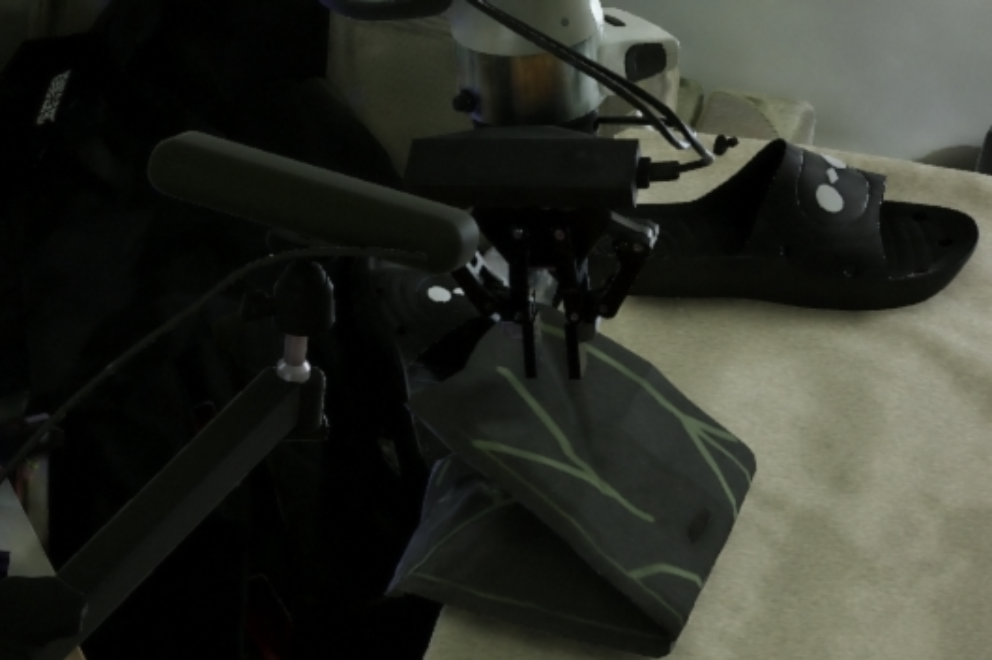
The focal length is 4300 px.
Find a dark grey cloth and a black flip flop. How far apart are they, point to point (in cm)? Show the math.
Dark grey cloth: at (534, 511), depth ≈ 251.5 cm
Black flip flop: at (831, 225), depth ≈ 288.6 cm
Difference in the image plane ≈ 29.0 cm
Depth difference = 288.6 − 251.5 = 37.1 cm
Straight-line distance = √(difference in the image plane² + depth difference²) = √(29.0² + 37.1²) = 47.1 cm
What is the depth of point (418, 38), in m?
3.807
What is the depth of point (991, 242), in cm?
297.9
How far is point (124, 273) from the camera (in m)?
3.684
